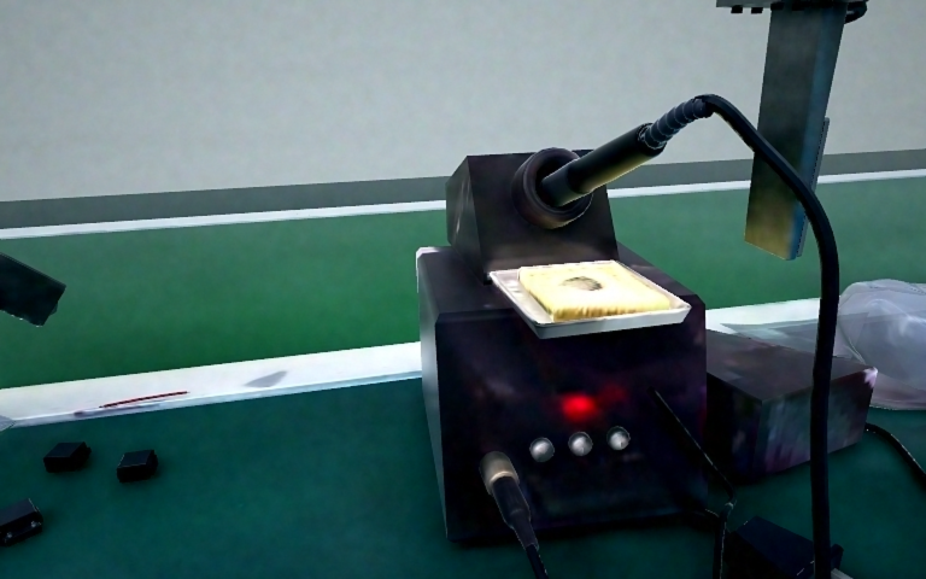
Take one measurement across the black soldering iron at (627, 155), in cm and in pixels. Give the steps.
Actual span ≈ 1.3 cm
Edge pixels: (617, 137), (634, 168)
Span in the image = √((634 − 617)² + (168 − 137)²) = 35 px
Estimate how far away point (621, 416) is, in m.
0.28
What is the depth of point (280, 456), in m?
0.35
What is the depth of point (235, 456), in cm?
35.4
